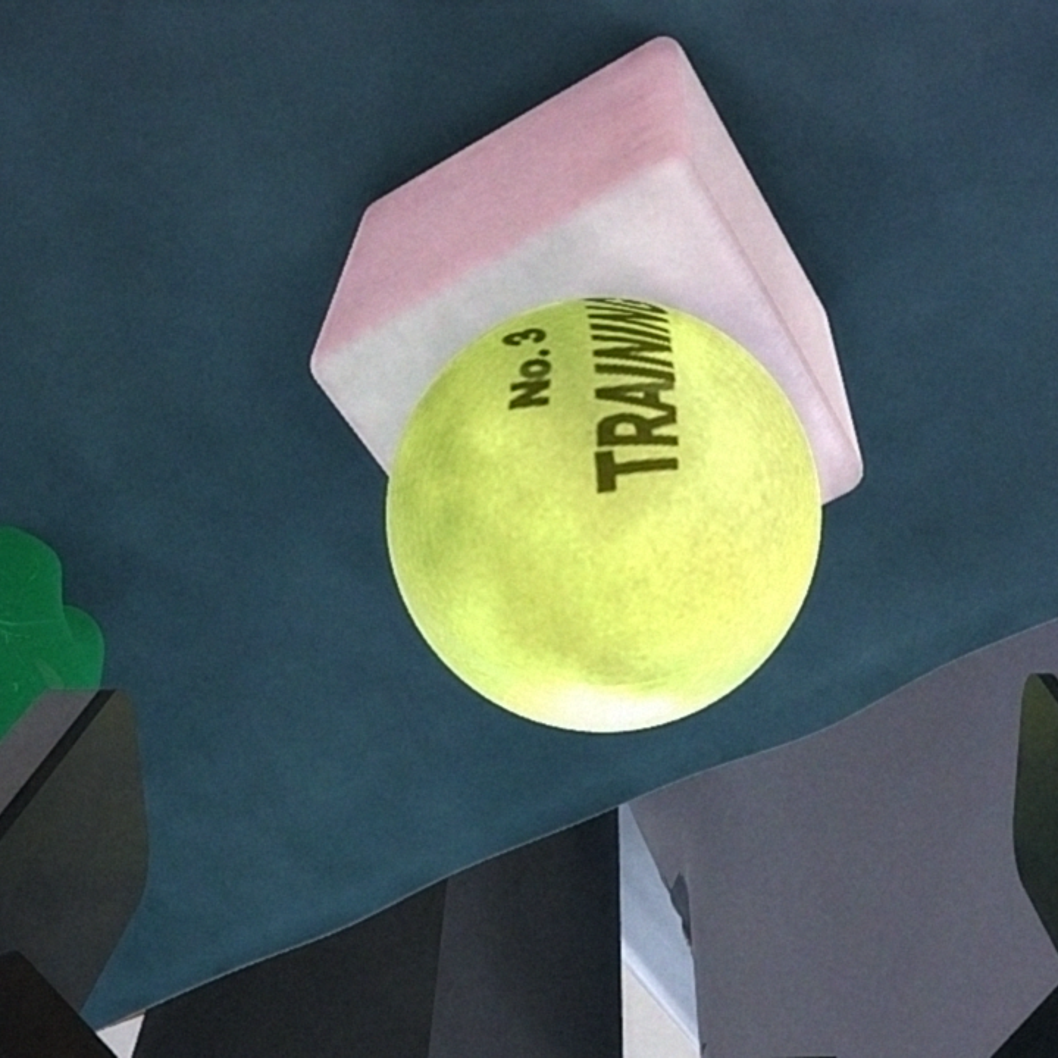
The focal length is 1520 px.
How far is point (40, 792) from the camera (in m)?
0.121
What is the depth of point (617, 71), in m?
0.287
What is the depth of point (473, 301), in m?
0.248
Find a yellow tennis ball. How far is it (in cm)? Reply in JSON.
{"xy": [645, 434], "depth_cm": 20.5}
